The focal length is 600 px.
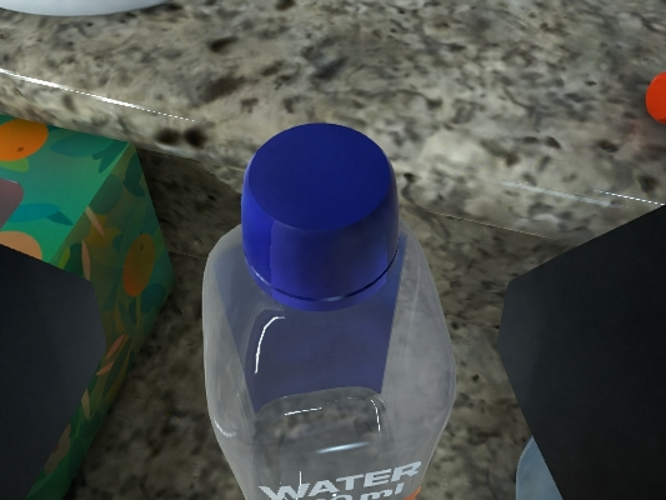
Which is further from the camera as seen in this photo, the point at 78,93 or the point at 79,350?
the point at 78,93

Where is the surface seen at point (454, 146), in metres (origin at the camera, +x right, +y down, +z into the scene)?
(0.040, -0.034, 0.198)

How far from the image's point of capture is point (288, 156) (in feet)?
0.351

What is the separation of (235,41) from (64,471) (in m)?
0.181

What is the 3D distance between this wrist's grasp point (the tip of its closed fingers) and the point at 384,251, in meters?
0.027

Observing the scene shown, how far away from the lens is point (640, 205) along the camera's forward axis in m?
0.190

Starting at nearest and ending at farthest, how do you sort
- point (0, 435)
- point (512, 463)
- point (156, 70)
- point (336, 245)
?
point (0, 435) < point (336, 245) < point (156, 70) < point (512, 463)

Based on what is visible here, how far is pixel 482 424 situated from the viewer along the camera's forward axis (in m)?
0.262

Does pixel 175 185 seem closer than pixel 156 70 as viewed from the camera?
No

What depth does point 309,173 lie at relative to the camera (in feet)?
0.344

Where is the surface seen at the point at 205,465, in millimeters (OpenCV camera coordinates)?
(-53, 90, 250)

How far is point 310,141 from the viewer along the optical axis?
10.9 centimetres

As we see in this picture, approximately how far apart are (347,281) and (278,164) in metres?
0.024

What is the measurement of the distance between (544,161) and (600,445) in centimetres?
15.0

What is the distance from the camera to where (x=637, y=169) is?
0.192 m

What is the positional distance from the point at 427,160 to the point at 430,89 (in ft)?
0.099

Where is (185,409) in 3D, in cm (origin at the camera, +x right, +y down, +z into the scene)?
(-6.5, 7.0, 26.4)

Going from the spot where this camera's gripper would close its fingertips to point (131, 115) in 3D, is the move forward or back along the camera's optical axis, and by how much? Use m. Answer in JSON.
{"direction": "forward", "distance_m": 0.131}

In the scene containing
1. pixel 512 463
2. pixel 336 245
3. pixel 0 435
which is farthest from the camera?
pixel 512 463

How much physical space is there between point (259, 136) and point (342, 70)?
0.040 metres

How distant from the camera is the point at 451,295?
0.898ft

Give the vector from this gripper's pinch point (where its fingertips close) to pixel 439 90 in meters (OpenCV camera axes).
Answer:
(0.042, -0.065, 0.126)

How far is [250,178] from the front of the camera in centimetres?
10.4

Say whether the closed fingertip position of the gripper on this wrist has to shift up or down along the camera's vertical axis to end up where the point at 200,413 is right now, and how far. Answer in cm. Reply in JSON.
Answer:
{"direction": "down", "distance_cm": 6.3}

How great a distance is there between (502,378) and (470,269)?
58 mm

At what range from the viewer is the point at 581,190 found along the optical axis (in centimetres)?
19.2

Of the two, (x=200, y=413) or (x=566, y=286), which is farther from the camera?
(x=200, y=413)
